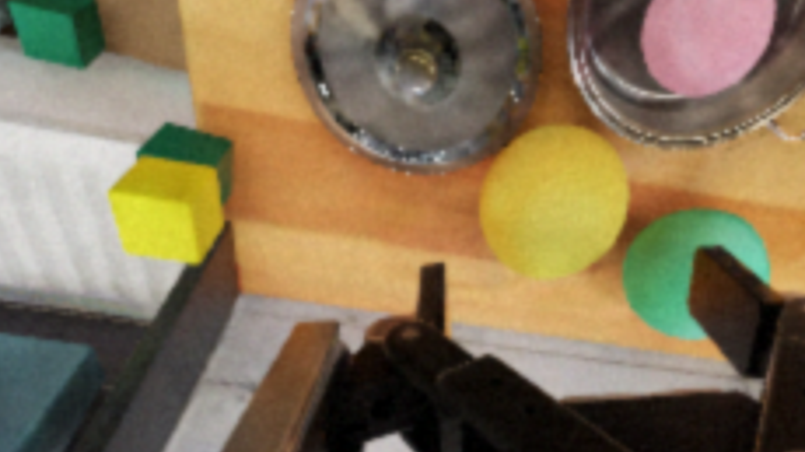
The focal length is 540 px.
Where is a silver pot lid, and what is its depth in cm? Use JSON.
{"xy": [386, 5], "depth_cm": 20.6}
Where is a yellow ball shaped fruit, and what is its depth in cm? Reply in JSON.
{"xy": [579, 208], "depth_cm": 20.2}
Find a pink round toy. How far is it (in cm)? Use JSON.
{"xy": [687, 36], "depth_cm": 17.1}
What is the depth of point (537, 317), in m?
0.32
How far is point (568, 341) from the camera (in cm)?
33.0
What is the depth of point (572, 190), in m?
0.20
